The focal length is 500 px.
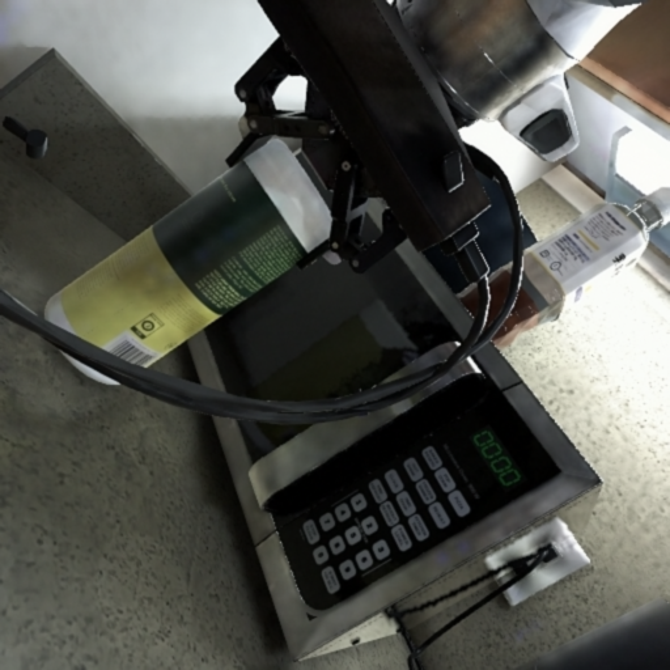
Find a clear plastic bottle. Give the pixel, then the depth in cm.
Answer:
(572,267), 44.0 cm

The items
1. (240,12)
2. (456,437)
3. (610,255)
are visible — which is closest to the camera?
(456,437)

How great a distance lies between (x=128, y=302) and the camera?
0.346 metres

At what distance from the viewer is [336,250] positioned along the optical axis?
1.136 ft

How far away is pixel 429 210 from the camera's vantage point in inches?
7.96

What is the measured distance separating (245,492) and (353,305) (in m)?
0.193

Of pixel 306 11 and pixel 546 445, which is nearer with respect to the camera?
pixel 306 11

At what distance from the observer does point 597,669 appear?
0.401 m

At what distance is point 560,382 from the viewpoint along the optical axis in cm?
74.1

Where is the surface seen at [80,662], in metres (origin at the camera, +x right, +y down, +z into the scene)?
(-0.126, 0.163, 0.248)

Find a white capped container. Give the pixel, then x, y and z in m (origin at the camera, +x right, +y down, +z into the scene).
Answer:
(104, 309), at (-0.160, -0.018, 0.347)

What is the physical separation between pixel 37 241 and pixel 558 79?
16.64 inches

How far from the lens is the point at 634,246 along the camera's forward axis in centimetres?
43.5

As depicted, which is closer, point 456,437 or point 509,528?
point 509,528

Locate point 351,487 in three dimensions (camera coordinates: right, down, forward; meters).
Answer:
(0.013, 0.121, 0.395)

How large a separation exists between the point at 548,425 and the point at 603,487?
39.0cm

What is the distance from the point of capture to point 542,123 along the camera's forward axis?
0.264 metres

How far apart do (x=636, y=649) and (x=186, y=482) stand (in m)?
0.389

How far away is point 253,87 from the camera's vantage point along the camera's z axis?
319 millimetres
